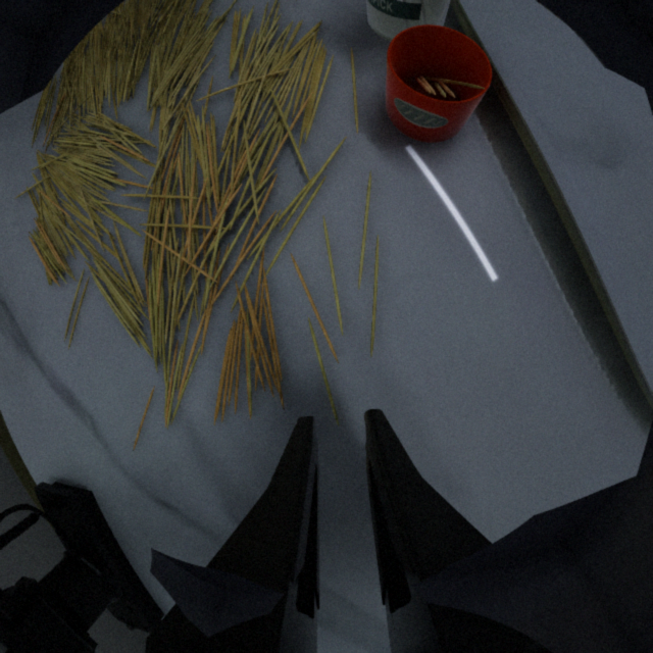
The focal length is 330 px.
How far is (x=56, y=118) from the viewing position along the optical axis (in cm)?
17.0

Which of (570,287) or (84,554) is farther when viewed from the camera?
(84,554)

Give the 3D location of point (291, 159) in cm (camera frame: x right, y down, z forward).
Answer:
(-1.9, -8.8, 15.9)

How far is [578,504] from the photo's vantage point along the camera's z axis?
0.47 inches

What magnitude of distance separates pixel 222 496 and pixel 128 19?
374 mm

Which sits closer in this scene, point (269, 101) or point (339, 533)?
point (269, 101)

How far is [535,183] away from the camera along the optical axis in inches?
5.62

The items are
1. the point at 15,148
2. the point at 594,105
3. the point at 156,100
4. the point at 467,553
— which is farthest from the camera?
the point at 15,148

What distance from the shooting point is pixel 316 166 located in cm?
15.7

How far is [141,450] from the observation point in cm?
19.8

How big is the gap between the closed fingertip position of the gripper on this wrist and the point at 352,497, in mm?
106

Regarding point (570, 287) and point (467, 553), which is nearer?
point (467, 553)

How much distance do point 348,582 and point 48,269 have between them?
1.057 ft

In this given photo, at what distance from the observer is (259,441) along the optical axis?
0.602 ft

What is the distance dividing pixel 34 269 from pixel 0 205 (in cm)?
10.5

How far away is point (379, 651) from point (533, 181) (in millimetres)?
403

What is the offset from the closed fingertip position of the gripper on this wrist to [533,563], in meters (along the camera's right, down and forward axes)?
(0.006, -0.019, -0.092)

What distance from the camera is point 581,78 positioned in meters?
0.103

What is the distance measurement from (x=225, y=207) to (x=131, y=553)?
1.034 ft

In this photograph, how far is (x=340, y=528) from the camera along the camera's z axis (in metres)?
0.186

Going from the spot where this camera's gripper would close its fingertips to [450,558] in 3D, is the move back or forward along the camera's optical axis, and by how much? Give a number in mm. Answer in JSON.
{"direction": "back", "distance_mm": 60}

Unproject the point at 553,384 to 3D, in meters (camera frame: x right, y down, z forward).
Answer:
(0.130, 0.033, 0.156)

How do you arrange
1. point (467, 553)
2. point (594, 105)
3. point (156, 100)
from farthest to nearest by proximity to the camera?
point (156, 100) > point (594, 105) > point (467, 553)

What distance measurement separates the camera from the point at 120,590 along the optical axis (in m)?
0.199

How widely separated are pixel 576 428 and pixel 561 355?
0.052 meters

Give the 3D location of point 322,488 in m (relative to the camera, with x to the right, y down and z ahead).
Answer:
(-0.002, 0.097, 0.183)

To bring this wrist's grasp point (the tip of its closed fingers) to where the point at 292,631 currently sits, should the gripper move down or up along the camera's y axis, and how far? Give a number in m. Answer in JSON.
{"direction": "down", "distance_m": 0.021}
